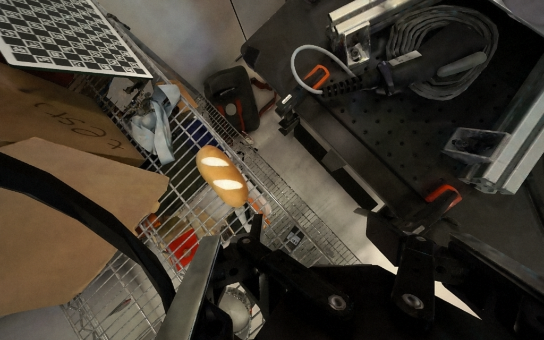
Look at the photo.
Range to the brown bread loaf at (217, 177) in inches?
12.8
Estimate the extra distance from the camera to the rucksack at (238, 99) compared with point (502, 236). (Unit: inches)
30.8
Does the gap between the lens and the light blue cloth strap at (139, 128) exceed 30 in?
no
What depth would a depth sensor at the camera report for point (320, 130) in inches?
12.5
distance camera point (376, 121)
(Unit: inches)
11.8
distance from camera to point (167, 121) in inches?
15.7
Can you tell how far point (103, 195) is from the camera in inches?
12.8
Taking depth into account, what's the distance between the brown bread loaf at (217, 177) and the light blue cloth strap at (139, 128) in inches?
9.4
